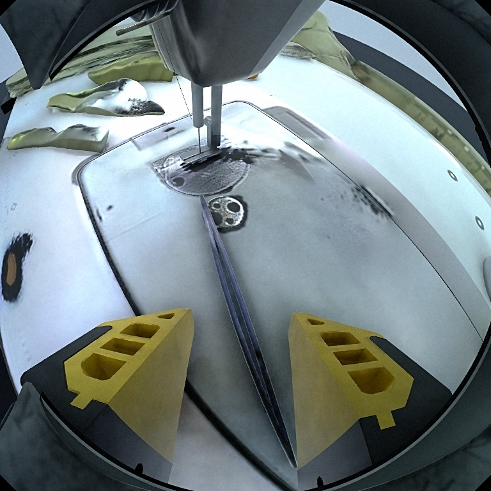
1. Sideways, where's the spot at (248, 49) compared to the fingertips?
0.2 cm to the right
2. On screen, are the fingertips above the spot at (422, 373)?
Yes
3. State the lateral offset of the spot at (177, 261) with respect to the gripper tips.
3.7 cm to the left
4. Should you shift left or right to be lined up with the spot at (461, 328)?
Right
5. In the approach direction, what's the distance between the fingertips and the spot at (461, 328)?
1.0 cm
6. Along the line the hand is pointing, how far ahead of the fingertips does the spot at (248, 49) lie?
3.6 cm
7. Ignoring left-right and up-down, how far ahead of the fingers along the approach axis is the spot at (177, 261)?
3.6 cm
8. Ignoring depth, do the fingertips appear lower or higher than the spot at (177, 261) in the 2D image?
Lower
